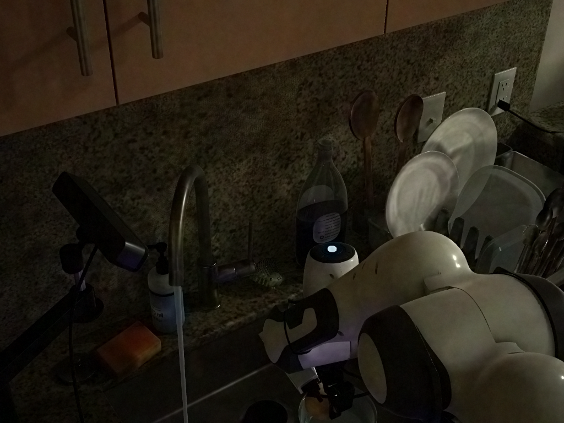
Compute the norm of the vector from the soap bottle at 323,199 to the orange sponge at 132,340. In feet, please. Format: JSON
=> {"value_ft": 1.5}
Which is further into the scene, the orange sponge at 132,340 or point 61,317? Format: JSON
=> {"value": "orange sponge at 132,340"}
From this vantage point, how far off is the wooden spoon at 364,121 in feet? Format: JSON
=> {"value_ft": 4.7}
